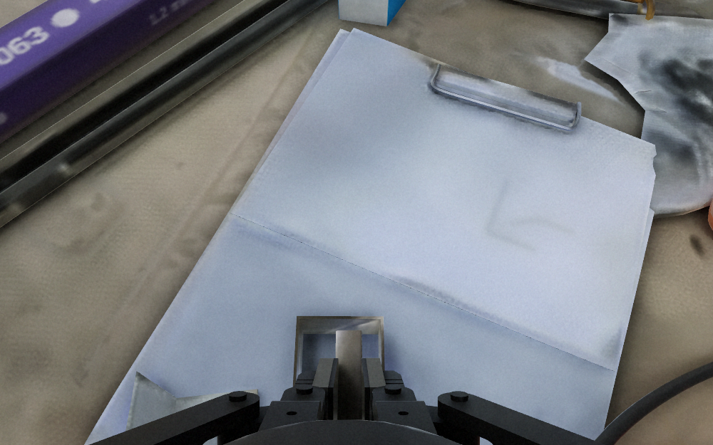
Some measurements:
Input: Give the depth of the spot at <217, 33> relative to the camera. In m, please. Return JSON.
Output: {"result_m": 0.371}
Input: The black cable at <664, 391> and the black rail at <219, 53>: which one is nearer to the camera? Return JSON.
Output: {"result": "black cable"}
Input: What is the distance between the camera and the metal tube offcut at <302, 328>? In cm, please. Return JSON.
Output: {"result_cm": 26.2}
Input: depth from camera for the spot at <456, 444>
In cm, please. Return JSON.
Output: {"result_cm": 6.7}
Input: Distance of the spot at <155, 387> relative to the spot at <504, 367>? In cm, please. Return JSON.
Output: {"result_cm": 16.6}
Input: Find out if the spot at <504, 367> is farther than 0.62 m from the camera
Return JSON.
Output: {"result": false}
